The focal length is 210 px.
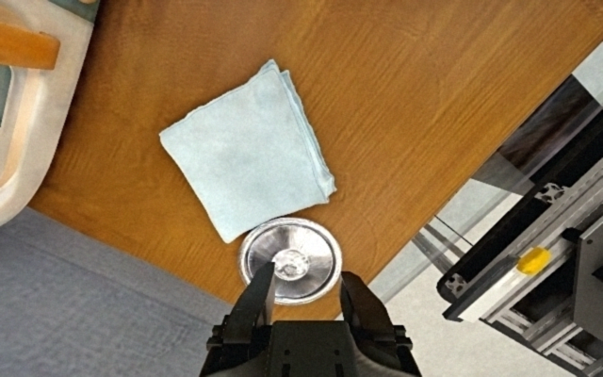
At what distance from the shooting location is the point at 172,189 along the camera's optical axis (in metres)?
0.182

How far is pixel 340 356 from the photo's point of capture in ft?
0.223

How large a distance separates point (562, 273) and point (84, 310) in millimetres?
560

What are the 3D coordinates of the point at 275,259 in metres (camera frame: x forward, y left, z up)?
(0.201, 0.025, -0.067)

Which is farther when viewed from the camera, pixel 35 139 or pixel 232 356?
pixel 35 139

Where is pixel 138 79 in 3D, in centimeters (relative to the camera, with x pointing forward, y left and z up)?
(15.6, 12.0, 8.0)

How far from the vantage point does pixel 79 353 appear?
197 mm

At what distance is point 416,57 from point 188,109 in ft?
0.571

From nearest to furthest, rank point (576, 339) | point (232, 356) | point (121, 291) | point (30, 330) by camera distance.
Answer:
point (232, 356) → point (30, 330) → point (121, 291) → point (576, 339)

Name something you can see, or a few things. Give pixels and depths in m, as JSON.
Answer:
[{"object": "blue cloth", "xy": [285, 172], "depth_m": 0.167}]

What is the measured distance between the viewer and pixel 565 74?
0.526ft

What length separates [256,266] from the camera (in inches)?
8.10

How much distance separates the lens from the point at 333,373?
0.063 meters

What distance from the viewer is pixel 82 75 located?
15.4cm

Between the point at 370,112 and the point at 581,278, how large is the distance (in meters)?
0.260

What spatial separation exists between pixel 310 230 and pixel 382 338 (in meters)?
0.107

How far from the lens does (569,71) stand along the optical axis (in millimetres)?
160
